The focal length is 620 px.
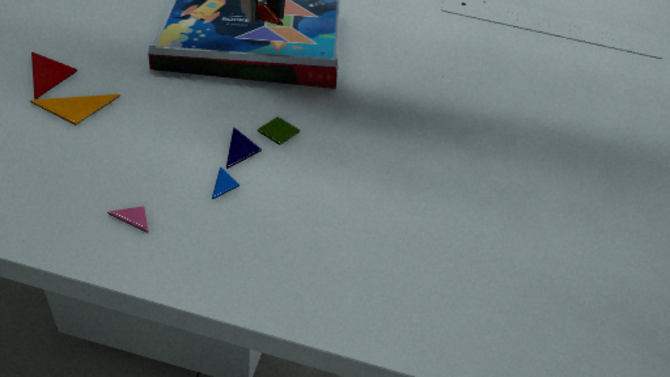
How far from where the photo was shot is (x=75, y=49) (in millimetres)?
662

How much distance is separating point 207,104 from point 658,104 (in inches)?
20.00

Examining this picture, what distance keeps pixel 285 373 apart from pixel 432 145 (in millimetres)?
765

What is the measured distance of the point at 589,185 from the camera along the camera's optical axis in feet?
1.948

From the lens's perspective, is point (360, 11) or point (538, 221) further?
point (360, 11)

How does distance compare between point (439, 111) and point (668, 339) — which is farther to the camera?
point (439, 111)

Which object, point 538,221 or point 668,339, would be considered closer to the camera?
point 668,339

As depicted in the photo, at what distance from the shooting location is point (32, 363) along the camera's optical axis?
1.185 m

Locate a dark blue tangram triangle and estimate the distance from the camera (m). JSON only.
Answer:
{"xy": [238, 147], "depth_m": 0.572}

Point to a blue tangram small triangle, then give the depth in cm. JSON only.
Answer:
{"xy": [227, 182], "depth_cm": 53.7}

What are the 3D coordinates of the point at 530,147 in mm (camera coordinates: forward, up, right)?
(626, 42, 198)

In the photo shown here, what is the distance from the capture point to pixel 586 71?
0.746 meters

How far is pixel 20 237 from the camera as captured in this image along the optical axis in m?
0.475

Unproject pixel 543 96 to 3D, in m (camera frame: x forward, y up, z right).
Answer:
(0.696, 0.104, 0.235)

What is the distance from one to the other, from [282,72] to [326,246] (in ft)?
0.754

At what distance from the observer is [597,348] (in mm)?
460

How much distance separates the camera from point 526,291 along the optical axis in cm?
49.2

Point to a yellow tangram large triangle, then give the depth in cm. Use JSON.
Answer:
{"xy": [76, 106], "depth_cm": 58.8}

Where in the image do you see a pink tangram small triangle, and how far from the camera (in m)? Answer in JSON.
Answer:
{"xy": [131, 214], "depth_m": 0.499}

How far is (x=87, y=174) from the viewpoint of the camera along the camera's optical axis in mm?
531

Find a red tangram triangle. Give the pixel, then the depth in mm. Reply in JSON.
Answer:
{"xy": [41, 68], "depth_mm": 625}

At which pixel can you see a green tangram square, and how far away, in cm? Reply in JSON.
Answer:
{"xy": [278, 135], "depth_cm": 59.0}
